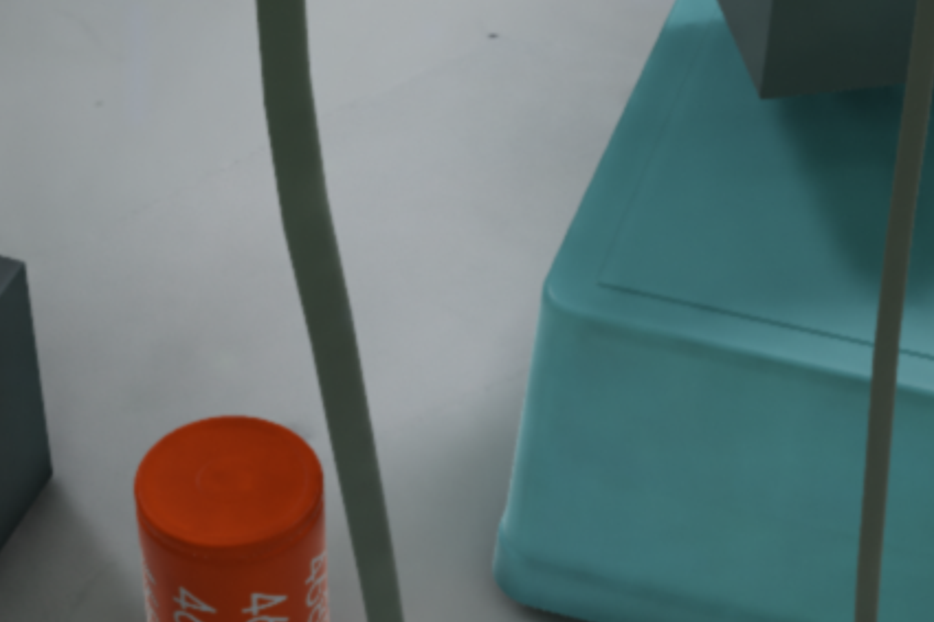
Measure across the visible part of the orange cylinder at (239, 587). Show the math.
Actual size ≈ 4.5 cm
Edge pixels: (145, 591), (327, 584)
Size in the image = sqrt((327 - 145)^2 + (591 - 584)^2) = 182 px
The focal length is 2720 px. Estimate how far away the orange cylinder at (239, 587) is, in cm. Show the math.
Distance = focal length * actual size / size in the image = 2720 * 4.5 / 182 = 67.3 cm
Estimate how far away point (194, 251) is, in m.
0.846
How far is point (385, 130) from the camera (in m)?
0.889
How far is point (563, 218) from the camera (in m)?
0.854
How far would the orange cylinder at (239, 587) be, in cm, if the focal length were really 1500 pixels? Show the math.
Distance = focal length * actual size / size in the image = 1500 * 4.5 / 182 = 37.1 cm
